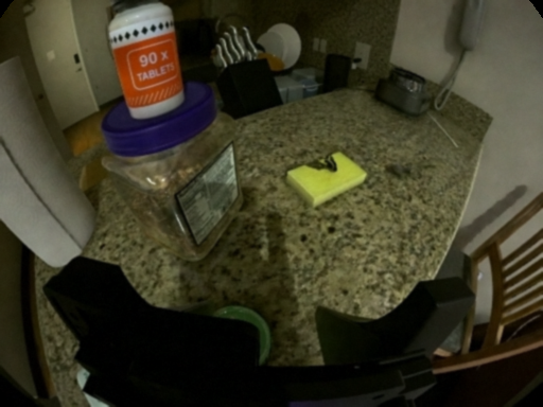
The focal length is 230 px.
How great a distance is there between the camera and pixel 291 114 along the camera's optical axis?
0.516 m

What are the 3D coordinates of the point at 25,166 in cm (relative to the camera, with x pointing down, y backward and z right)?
(-4.3, -14.9, -28.6)

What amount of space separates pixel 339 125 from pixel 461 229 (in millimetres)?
794

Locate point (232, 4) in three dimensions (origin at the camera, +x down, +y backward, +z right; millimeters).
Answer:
(-1377, -1126, -268)

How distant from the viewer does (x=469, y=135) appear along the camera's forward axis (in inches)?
21.85

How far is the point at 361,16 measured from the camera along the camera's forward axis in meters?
0.646

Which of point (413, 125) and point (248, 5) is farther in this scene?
point (248, 5)

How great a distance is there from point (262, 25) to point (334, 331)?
4.901ft

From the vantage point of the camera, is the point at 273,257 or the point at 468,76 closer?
the point at 273,257

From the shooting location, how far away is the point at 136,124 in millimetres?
147

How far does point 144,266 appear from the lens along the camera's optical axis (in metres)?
0.251

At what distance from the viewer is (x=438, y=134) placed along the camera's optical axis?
51.9cm

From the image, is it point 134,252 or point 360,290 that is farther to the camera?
point 134,252

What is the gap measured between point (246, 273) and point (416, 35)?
938 millimetres

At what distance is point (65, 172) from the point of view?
0.225 meters

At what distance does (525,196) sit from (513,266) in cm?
27.4

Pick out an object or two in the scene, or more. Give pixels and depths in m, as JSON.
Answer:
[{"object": "wooden chair", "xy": [458, 260], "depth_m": 0.602}, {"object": "wall telephone", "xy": [465, 54], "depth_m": 0.425}, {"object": "yellow sponge", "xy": [319, 189], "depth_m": 0.320}, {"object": "clear container", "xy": [207, 182], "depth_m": 0.212}, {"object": "white bottle", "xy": [154, 73], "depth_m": 0.127}]

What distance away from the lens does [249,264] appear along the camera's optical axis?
0.261 m
